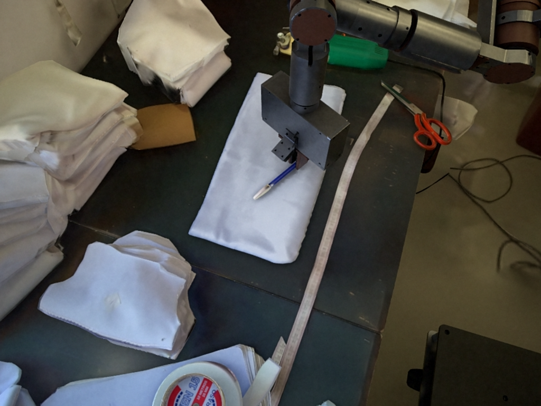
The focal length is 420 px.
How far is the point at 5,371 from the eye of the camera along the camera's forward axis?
1.954ft

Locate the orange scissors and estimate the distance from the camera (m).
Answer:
(430, 134), 0.810 m

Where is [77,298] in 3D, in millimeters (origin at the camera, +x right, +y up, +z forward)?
(-283, -140, 615)

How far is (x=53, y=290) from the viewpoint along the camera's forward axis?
62.4cm

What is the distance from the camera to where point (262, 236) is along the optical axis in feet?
2.313

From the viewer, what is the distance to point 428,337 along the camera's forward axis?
1193 mm

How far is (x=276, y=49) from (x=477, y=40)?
1.479ft

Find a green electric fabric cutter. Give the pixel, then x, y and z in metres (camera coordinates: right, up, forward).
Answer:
(345,57), at (0.155, 0.302, 0.870)

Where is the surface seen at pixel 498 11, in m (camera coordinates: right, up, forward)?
(0.324, 0.271, 0.594)

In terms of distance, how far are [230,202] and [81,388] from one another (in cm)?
35.9

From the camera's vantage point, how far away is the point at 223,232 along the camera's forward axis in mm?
708

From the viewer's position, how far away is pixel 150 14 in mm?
789

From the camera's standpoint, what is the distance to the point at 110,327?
0.602 meters

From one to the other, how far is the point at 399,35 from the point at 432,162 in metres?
0.849

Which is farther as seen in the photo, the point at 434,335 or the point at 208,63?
the point at 434,335

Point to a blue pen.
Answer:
(269, 185)

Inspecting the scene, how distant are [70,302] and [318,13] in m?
0.520

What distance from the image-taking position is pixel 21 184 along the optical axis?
1.983 ft

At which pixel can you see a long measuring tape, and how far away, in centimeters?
(283, 356), 62.9 centimeters

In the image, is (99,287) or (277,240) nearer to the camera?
(99,287)

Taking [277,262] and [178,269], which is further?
[277,262]
